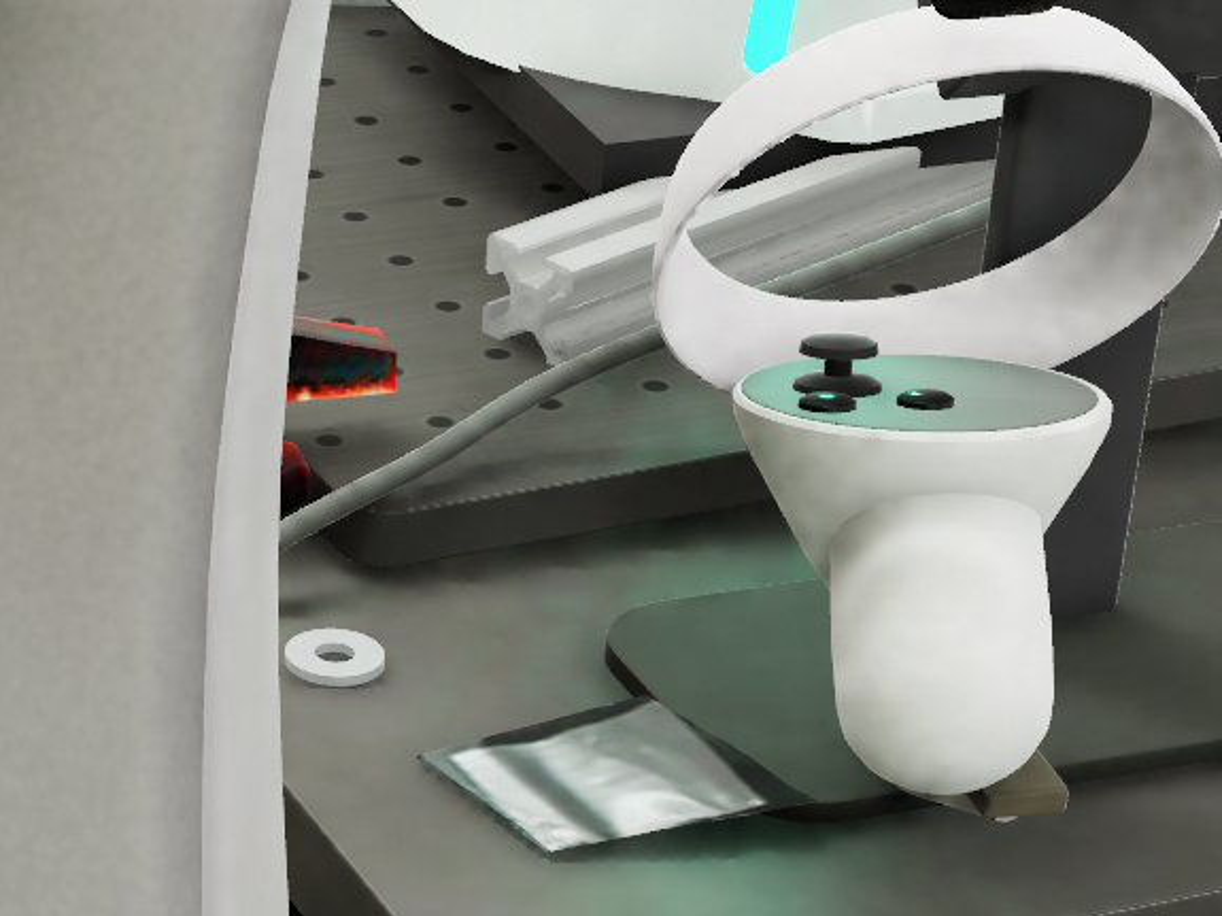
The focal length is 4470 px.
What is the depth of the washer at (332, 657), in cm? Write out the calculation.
Actual size: about 1.9 cm
Opposite edges: (285, 657), (384, 657)
Size in the image = 384 - 285 = 99 px
Distance from the camera = focal length * actual size / size in the image = 4470 * 1.9 / 99 = 85.8 cm
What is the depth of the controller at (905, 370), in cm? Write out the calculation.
Actual size: about 8.2 cm
Opposite edges: (652, 284), (1102, 438)
Size in the image = sqrt((1102 - 652)^2 + (438 - 284)^2) = 476 px
Distance from the camera = focal length * actual size / size in the image = 4470 * 8.2 / 476 = 77.0 cm
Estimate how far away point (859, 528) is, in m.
0.77
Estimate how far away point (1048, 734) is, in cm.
83.4
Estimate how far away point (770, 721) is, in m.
0.83
